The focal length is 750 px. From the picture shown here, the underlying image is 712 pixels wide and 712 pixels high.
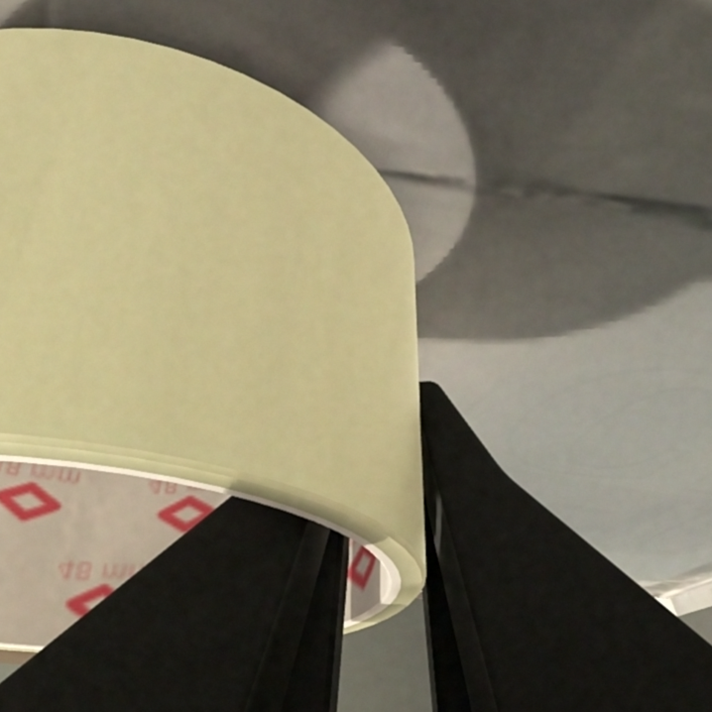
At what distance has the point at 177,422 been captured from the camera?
2.43 inches

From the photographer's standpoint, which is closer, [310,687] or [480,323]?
[310,687]

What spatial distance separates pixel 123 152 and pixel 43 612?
3.31 inches

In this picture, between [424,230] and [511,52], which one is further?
[424,230]

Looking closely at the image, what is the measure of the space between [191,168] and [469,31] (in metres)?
0.046

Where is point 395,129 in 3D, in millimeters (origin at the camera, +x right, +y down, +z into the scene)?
(6, -35, 112)

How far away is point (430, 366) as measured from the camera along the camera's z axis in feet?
0.568

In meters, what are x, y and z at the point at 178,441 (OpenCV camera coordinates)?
(-0.014, 0.007, 0.061)

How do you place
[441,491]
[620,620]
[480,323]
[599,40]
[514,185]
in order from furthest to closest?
[480,323] > [514,185] > [599,40] > [441,491] > [620,620]

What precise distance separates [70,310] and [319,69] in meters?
0.057

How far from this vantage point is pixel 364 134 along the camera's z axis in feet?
0.372

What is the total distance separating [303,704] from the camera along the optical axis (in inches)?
3.66

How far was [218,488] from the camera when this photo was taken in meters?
0.065

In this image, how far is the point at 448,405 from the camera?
0.330 feet

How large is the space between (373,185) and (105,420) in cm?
5.0

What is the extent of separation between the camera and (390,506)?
3.01 inches

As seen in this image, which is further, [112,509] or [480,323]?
[480,323]

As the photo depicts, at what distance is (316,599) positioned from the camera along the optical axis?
9.9cm

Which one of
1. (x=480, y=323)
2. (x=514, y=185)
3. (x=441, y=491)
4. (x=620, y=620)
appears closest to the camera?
(x=620, y=620)

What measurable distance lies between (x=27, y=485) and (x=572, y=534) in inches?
3.92

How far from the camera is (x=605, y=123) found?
0.110 metres

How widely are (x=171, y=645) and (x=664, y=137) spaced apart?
0.325 ft

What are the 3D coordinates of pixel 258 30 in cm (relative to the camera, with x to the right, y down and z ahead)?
(-1.3, -4.4, 9.8)
